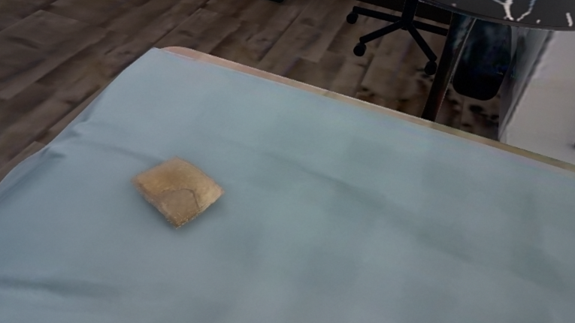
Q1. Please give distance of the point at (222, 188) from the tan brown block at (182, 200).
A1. About 4.3 centimeters

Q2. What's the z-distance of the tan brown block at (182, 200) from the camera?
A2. About 53.2 centimeters

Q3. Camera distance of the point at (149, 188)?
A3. About 53.7 centimeters

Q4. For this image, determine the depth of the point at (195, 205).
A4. About 53.5 centimeters

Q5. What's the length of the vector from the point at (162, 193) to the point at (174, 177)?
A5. About 2.8 centimeters

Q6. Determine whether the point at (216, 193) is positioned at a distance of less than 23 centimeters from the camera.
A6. No

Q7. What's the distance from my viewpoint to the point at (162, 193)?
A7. About 53.2 centimeters

